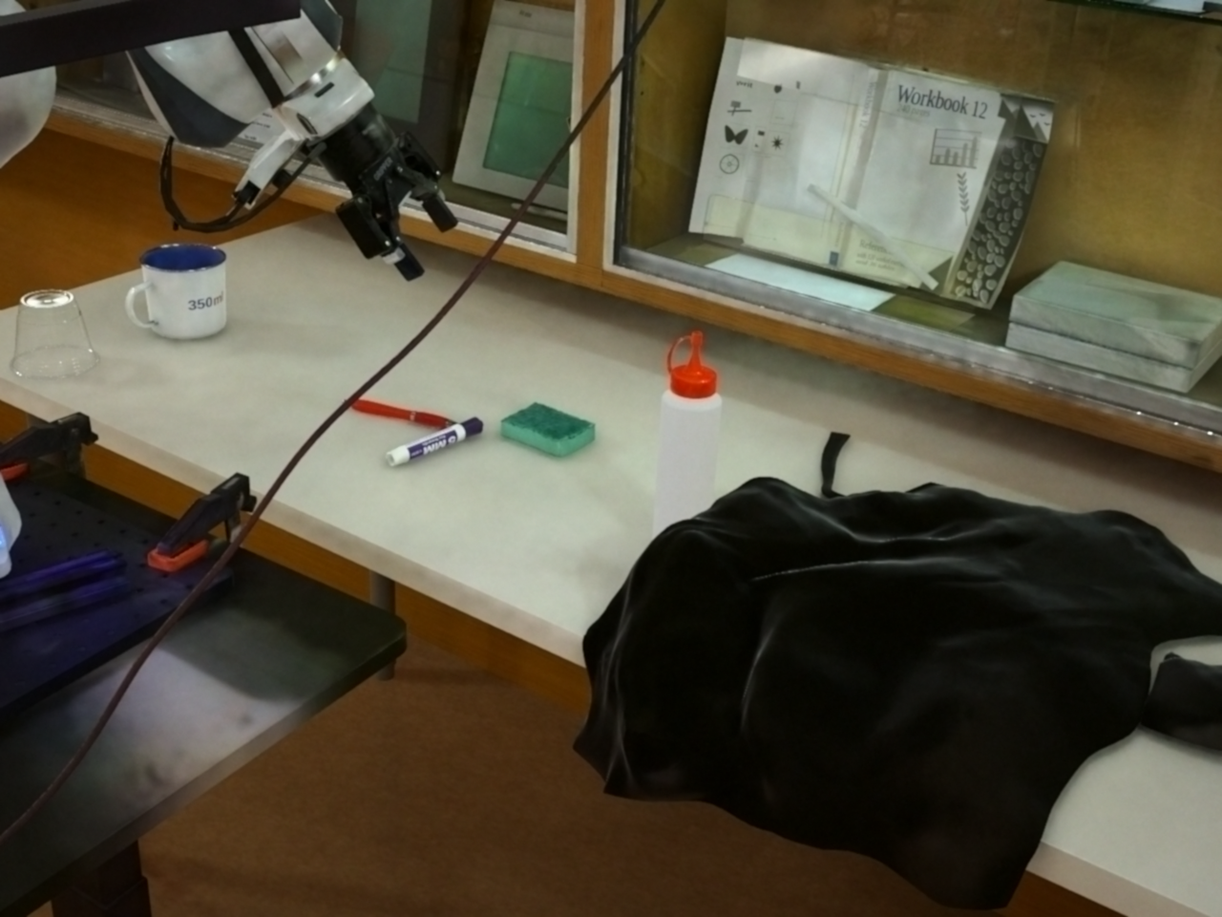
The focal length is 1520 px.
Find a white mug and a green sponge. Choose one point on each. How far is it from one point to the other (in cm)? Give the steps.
White mug: at (183, 271), depth ≈ 173.3 cm
Green sponge: at (537, 428), depth ≈ 156.3 cm
Difference in the image plane ≈ 44.9 cm
Depth difference = 173.3 − 156.3 = 17.0 cm
Straight-line distance = √(difference in the image plane² + depth difference²) = √(44.9² + 17.0²) = 48.0 cm
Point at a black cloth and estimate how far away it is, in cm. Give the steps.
Position in the image: (804, 712)
Edge pixels: (617, 591), (1128, 735)
Span in the image = √((1128 − 617)² + (735 − 591)²) = 531 px
Actual span ≈ 40.8 cm
Depth = focal length × actual span / span in the image = 1520 × 40.8 / 531 = 116.8 cm
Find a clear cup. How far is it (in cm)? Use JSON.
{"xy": [42, 354], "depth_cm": 165.2}
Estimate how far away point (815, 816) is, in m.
1.076
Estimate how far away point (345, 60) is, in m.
1.424
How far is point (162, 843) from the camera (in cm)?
213.3
